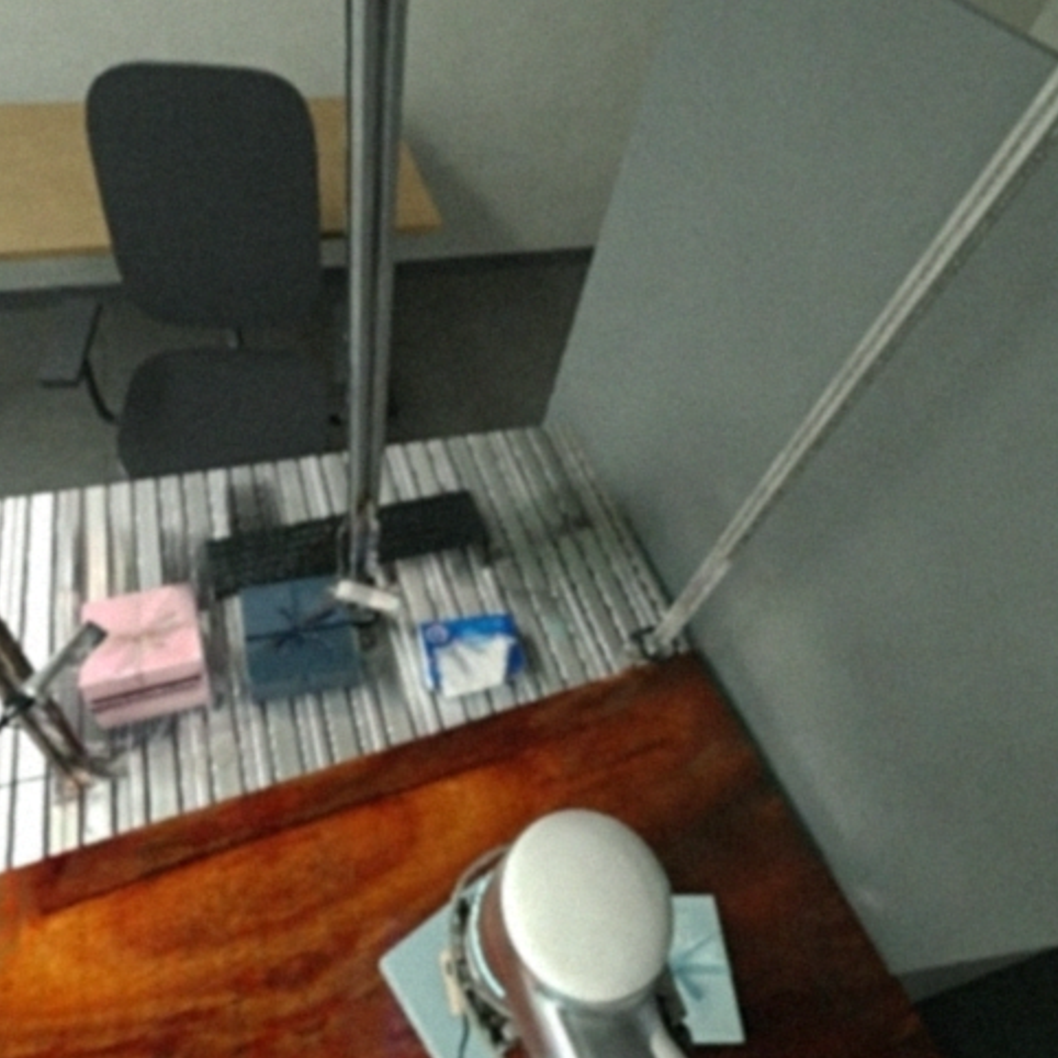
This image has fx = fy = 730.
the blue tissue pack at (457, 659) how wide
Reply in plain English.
About 0.142 m across.
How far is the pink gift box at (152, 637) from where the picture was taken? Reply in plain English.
About 0.974 m.
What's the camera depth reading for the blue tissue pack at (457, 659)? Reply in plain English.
Around 1.053 m.
